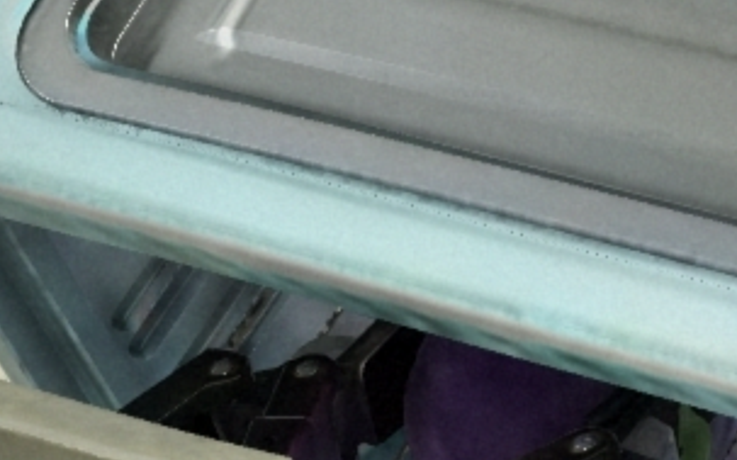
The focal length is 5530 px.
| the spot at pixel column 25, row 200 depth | 1121 mm. |
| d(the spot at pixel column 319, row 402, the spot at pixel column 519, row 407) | 40 mm. |
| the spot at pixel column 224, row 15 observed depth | 1138 mm. |
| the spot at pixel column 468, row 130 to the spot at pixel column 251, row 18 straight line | 63 mm. |
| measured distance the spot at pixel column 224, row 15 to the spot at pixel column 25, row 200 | 58 mm. |
